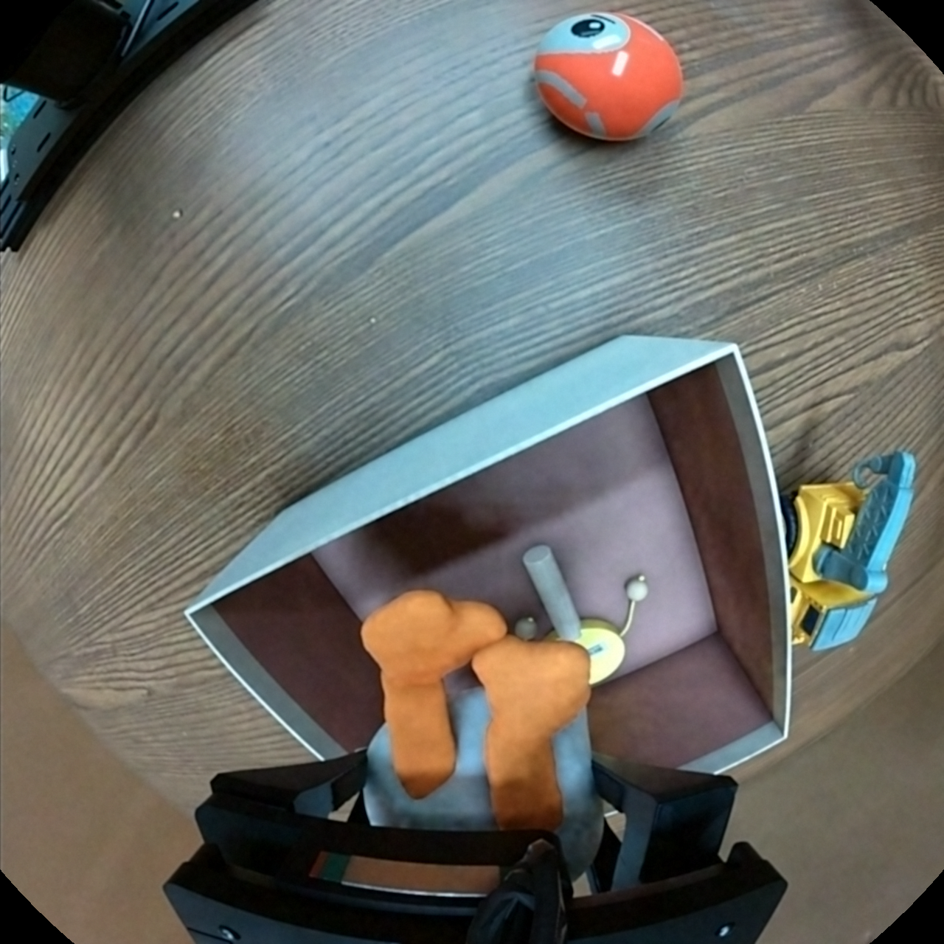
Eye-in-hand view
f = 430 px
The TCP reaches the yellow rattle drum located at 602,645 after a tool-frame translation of 70 mm right, 16 mm up and 83 mm forward.
